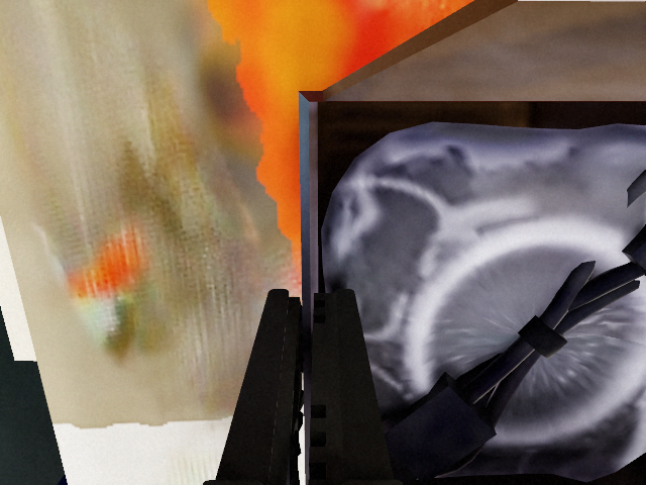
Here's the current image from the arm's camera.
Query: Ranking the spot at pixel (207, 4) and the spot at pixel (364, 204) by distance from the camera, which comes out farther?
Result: The farther one is the spot at pixel (207, 4).
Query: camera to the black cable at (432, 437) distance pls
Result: That's 8.8 centimeters.
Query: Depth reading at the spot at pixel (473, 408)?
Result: Depth: 8.7 centimeters.
